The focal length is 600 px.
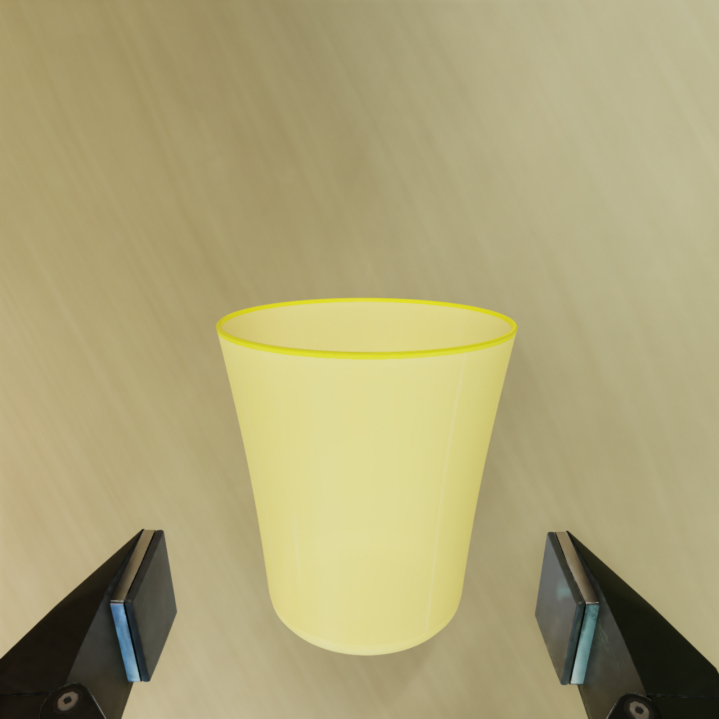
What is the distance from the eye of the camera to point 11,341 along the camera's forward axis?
0.230 meters

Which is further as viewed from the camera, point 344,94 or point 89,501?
point 89,501

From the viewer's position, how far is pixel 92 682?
0.112m

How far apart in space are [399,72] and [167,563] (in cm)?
15.5

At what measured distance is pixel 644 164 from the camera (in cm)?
17.4

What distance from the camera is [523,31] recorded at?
6.99 inches

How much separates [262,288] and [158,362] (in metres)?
0.048

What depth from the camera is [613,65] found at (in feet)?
0.568

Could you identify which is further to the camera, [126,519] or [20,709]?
[126,519]

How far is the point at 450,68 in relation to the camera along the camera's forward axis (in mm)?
183

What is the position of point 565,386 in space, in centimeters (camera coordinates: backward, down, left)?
(-18.5, 0.8, -6.3)

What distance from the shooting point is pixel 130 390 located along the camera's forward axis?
8.69 inches

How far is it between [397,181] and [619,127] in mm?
66

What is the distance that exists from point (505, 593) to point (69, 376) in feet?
0.570

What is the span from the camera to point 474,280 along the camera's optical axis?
18.8cm

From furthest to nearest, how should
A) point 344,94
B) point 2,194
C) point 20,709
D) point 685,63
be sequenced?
1. point 2,194
2. point 344,94
3. point 685,63
4. point 20,709

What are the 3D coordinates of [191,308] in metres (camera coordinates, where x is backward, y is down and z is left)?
(-0.212, -0.018, 0.059)

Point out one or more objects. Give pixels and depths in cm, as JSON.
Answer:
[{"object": "yellow plastic cup", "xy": [388, 380], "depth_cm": 12.4}]
